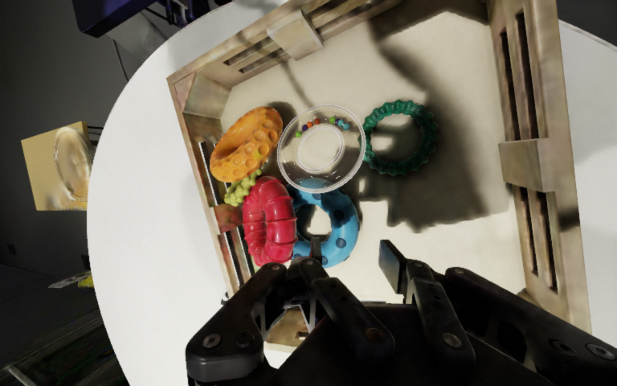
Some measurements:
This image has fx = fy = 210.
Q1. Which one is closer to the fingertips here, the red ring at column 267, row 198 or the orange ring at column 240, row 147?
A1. The red ring, it's closer.

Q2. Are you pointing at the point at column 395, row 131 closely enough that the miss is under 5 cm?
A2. No

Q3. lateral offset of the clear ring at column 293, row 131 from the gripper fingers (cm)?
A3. Close to 4.7 cm to the left.

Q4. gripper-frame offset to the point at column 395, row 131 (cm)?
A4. The fingertips will meet the point at column 395, row 131 after a gripper-frame move of 4.5 cm to the right, 9.1 cm up and 4.4 cm forward.

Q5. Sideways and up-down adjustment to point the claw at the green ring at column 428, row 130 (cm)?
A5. The offset is 6.5 cm to the right and 9.0 cm up.

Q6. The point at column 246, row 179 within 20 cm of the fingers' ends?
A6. Yes

